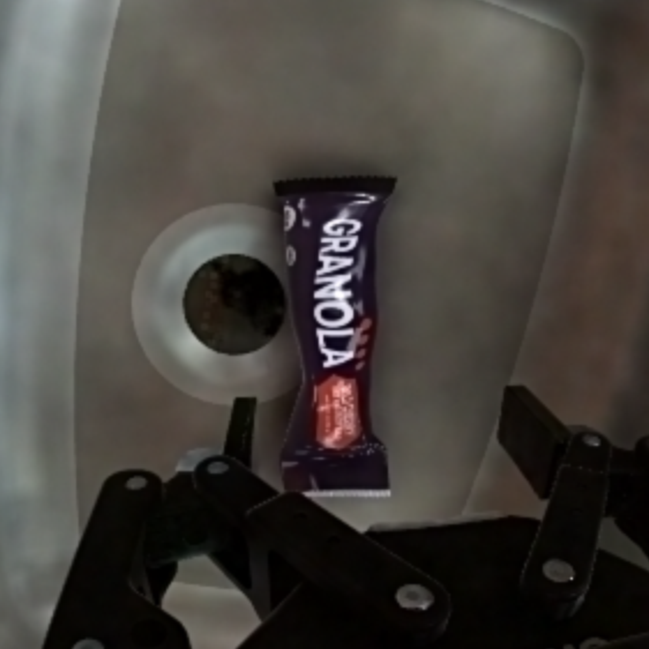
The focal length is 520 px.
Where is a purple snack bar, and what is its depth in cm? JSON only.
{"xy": [349, 209], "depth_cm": 19.4}
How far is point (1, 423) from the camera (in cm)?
20.7
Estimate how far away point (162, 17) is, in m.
0.176
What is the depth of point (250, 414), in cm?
14.2
